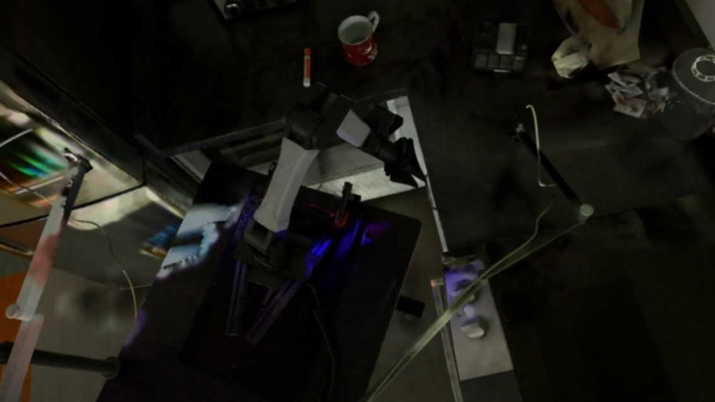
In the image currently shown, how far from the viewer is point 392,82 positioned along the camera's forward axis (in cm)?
138.4

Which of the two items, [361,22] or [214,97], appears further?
[214,97]

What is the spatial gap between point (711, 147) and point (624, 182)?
0.205 metres

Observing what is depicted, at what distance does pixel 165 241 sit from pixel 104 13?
2.419ft

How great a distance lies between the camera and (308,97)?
1.043m

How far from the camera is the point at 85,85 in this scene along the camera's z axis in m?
1.216

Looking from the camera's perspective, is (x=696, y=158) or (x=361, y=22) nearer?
(x=696, y=158)

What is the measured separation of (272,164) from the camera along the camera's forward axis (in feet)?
4.300

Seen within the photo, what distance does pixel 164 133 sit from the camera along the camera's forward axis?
1.454 m

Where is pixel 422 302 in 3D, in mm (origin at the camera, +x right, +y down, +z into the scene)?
(239, 375, 1934)

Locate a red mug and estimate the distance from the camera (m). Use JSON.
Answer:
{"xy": [353, 40], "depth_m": 1.443}

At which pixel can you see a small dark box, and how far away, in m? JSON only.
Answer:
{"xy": [510, 50], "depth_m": 1.257}

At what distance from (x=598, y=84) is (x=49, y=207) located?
4.728 ft

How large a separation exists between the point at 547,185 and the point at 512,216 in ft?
0.601

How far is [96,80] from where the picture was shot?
49.93 inches

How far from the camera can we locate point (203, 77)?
1.502 m

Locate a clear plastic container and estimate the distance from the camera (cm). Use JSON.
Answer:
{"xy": [707, 71], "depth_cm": 105.7}

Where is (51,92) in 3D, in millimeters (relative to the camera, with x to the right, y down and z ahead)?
(-647, -230, 1082)

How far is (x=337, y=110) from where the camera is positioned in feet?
3.352

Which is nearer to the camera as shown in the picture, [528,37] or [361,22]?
[528,37]
